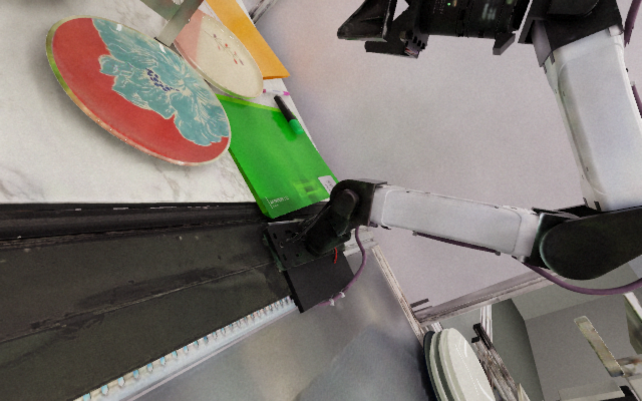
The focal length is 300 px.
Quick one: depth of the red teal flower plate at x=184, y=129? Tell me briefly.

Looks like 16.0 inches.

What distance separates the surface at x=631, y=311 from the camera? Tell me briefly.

About 22.7 inches.

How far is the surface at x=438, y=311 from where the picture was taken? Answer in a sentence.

I'd say 27.7 inches.

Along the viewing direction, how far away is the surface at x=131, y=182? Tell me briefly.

Close to 12.6 inches.

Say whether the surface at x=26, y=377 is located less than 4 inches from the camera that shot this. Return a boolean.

False

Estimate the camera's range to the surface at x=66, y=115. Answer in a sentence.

The depth is 11.9 inches.

